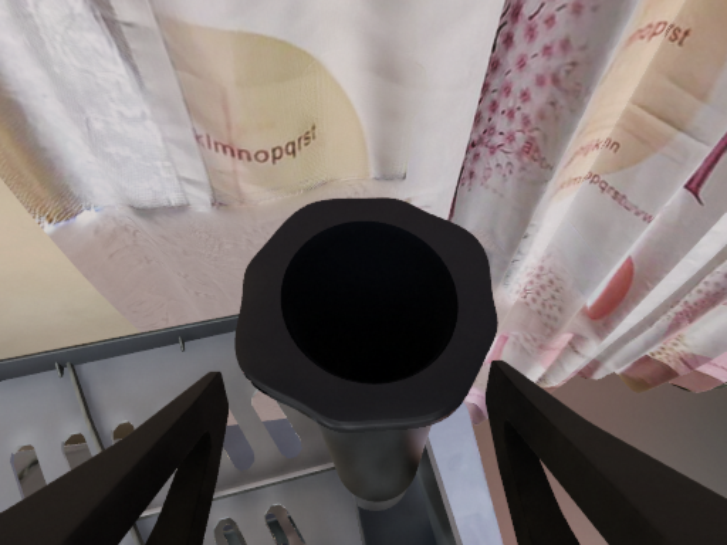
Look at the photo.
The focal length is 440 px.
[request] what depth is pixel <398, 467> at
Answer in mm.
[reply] 119 mm
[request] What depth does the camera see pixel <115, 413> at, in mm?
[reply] 172 mm
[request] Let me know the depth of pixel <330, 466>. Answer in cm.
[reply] 16 cm
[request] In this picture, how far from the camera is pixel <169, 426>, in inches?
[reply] 3 in
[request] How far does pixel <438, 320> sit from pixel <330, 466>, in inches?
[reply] 4 in
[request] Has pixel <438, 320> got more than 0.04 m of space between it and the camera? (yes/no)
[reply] yes
